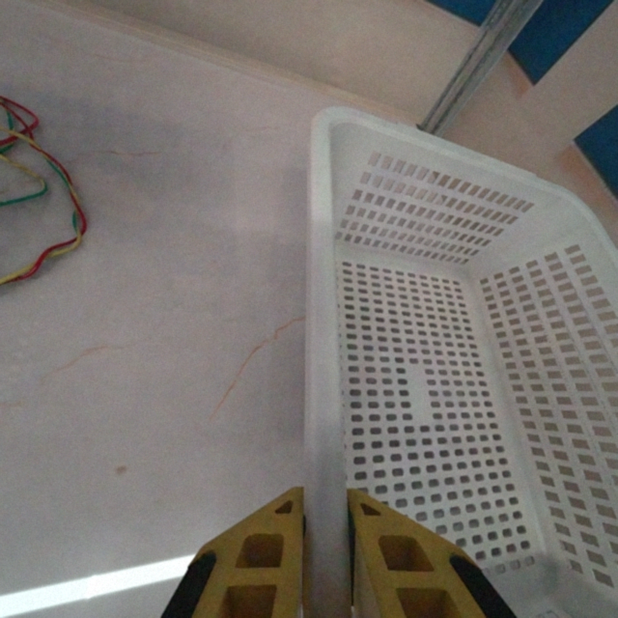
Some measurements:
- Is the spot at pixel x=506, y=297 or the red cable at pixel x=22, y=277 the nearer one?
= red cable at pixel x=22, y=277
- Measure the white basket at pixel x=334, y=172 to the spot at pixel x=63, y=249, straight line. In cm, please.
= 22.7
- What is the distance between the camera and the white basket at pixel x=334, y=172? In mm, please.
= 163
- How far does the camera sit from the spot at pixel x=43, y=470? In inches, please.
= 5.3
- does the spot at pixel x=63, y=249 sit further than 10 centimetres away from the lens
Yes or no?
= yes
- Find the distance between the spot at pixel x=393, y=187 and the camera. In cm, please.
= 17.8
